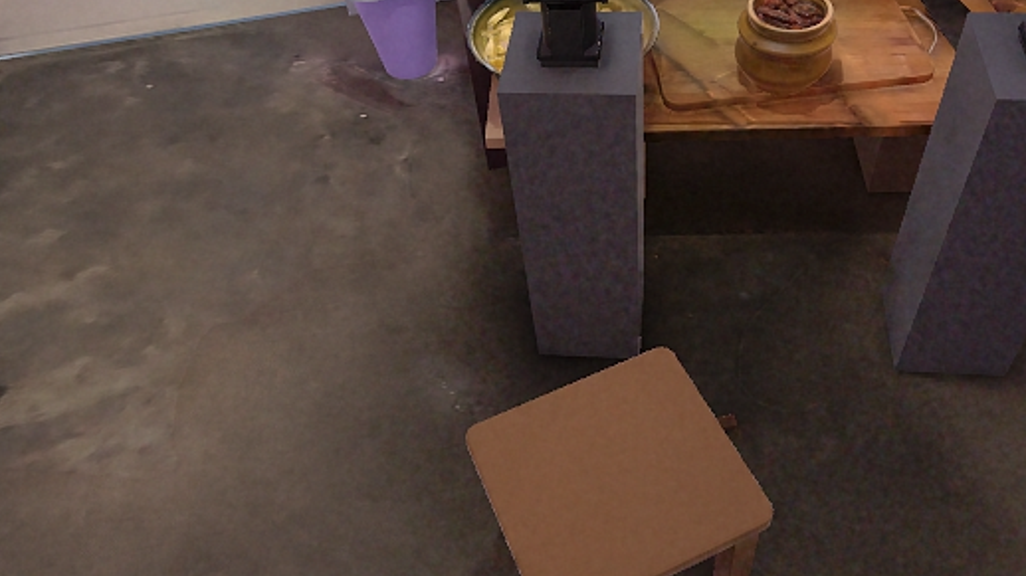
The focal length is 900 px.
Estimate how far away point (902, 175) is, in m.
1.384
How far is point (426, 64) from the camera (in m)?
1.669
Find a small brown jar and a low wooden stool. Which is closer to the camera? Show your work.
Small brown jar: at (763, 48), depth ≈ 112.8 cm
Low wooden stool: at (622, 513), depth ≈ 84.9 cm
Comparison: 84.9 < 112.8
Answer: low wooden stool
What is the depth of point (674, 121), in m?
1.203
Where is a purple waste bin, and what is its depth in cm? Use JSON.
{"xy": [409, 40], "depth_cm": 160.1}
